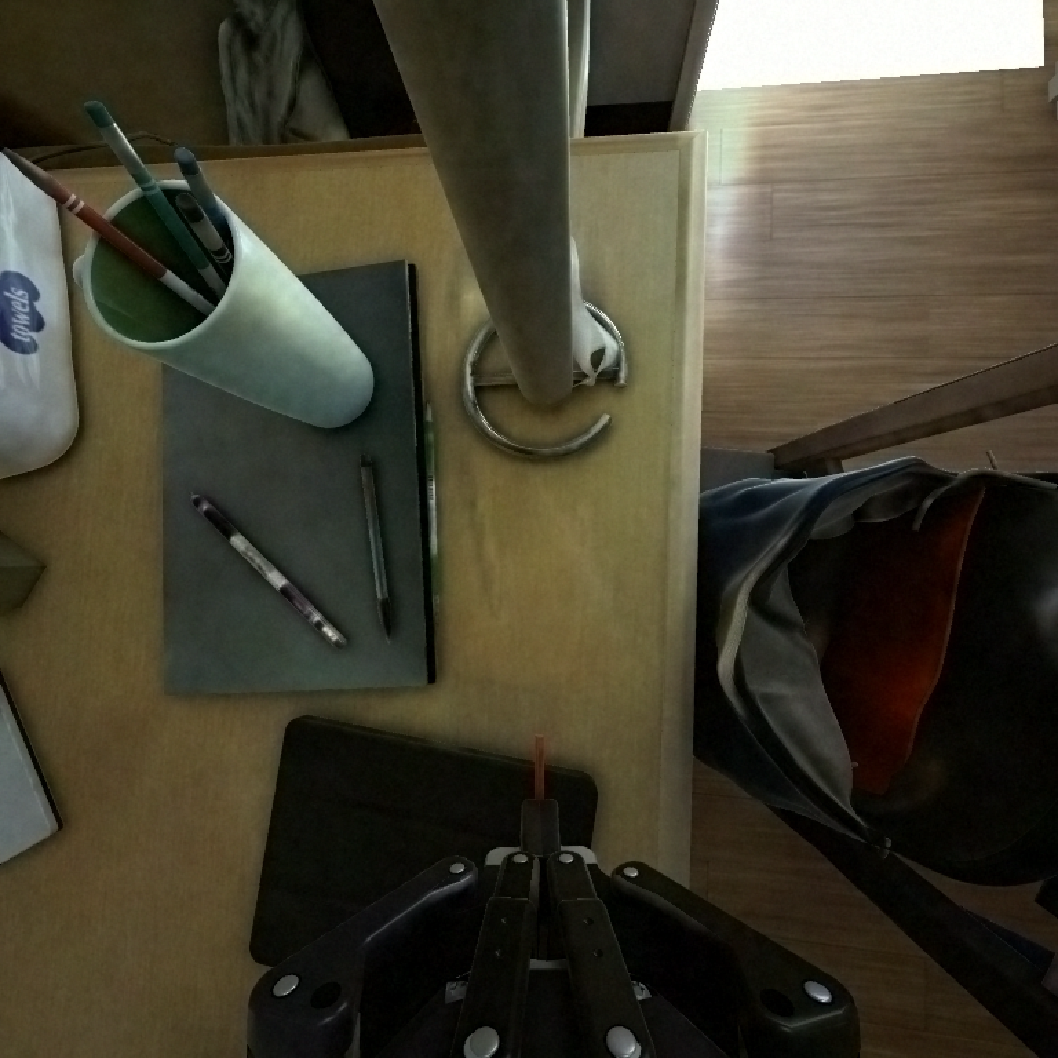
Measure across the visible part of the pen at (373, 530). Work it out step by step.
Real size ~ 14.8 cm
Endpoints: (363, 454), (389, 643)
Size in the image = sqrt((389 - 363)**2 + (643 - 454)**2) = 191 px
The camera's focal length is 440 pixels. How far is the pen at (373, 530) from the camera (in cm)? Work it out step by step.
Depth = focal length * real size / size in the image = 440 * 14.8 / 191 = 34.1 cm
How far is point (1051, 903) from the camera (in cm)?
23.6
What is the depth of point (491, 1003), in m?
0.084
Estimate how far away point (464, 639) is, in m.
0.355
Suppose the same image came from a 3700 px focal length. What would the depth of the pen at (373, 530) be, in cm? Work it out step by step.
Depth = focal length * real size / size in the image = 3700 * 14.8 / 191 = 286.7 cm
